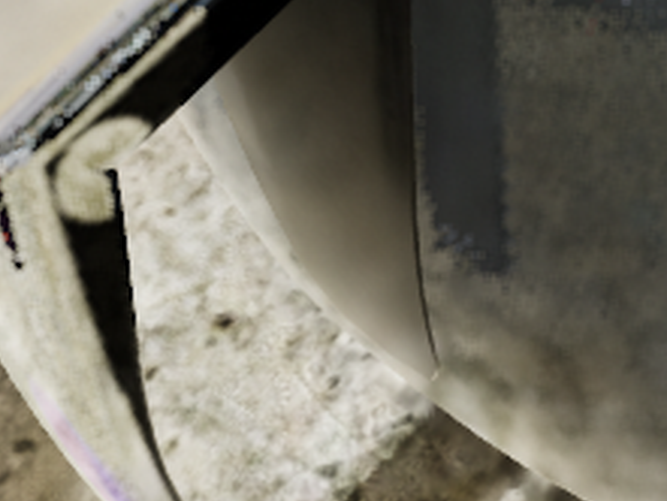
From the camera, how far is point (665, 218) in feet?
0.328

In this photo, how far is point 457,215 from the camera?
0.403 feet

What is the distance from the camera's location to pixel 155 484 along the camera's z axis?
130mm

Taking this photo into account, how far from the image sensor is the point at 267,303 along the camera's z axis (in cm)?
27.8

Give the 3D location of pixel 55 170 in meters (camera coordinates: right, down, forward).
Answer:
(-0.026, -0.008, 0.092)

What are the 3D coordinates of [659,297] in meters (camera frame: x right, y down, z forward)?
(0.038, 0.006, 0.110)

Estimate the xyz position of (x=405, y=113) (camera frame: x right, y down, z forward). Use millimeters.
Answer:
(9, -17, 115)

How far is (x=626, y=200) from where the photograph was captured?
0.332 ft

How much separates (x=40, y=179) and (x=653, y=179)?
6.1 cm

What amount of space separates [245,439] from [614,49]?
0.185m

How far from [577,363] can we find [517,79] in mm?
49

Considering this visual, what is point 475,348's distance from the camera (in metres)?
0.149

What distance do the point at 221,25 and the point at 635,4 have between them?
41mm

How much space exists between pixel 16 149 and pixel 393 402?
0.175 meters

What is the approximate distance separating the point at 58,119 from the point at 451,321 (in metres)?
0.076

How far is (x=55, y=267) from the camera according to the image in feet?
0.322

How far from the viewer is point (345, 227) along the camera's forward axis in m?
0.149

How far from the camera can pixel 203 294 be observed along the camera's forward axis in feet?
0.936
